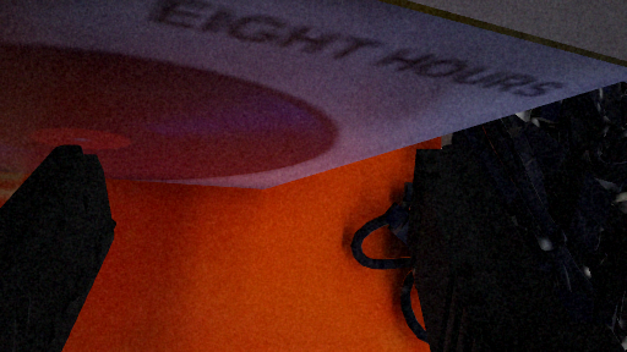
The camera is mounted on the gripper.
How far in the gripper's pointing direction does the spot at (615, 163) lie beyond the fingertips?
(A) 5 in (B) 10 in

(A)

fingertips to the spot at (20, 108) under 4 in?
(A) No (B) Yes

(B)

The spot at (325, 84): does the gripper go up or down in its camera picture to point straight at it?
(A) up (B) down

(A)

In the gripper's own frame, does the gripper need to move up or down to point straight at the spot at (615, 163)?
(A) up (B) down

(B)

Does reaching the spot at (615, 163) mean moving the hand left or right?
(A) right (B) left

(A)

